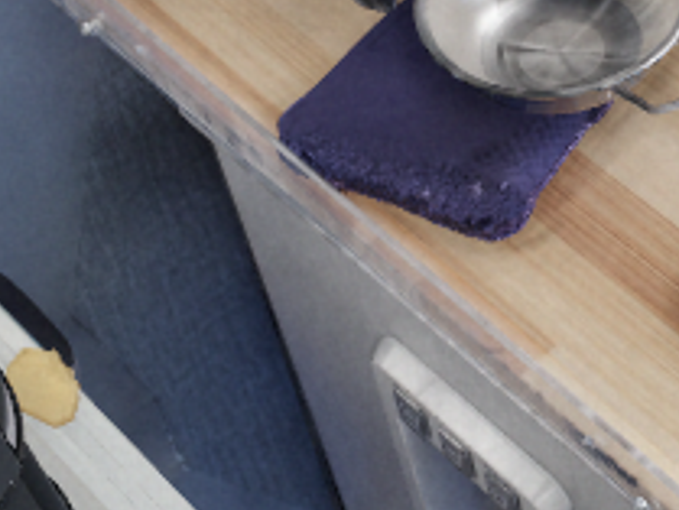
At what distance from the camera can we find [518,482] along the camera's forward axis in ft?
2.44

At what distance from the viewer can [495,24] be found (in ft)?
2.34

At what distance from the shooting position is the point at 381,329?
802 millimetres

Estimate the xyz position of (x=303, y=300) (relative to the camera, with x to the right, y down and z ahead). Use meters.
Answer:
(-0.016, 0.020, 0.874)

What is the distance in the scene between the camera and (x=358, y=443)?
95.1cm

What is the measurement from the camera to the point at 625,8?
2.317 ft

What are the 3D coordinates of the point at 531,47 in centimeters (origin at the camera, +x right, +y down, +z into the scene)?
(6.9, -7.4, 70.7)

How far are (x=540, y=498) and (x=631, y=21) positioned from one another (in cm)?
18.0

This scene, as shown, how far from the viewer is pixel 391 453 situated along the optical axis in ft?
2.99

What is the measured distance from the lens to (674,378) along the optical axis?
0.62 m

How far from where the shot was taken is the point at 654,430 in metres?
0.61

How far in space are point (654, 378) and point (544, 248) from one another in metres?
0.07
